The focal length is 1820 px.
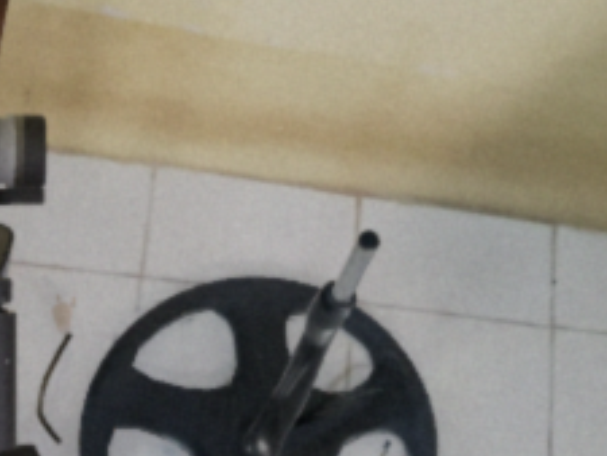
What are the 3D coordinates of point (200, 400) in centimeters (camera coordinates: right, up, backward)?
(-13.7, -23.3, -249.6)

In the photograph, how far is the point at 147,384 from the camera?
249.4 cm

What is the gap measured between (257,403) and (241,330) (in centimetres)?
10.9

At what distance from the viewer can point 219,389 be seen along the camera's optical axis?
98.68 inches

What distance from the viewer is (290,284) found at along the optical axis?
2.595 metres

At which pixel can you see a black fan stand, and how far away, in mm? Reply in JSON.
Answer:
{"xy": [263, 416], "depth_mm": 2323}

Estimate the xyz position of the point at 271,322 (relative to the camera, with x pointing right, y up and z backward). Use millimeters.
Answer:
(-45, -132, -2561)

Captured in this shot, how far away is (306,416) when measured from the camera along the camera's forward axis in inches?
98.79

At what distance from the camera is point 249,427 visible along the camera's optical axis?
248.9cm

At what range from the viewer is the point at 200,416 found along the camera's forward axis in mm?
2486

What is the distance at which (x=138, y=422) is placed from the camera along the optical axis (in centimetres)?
246.9

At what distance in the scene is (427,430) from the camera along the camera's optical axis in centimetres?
253.6
